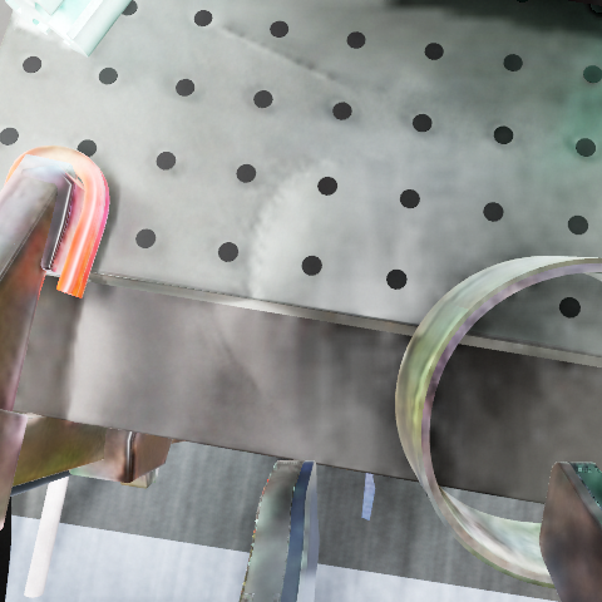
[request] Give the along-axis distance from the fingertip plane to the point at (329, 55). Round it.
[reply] 10 centimeters
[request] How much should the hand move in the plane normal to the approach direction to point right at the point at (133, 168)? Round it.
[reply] 8 centimeters left, 5 centimeters up
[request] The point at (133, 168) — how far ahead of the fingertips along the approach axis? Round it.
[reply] 8 centimeters
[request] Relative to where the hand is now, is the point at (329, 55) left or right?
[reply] Left
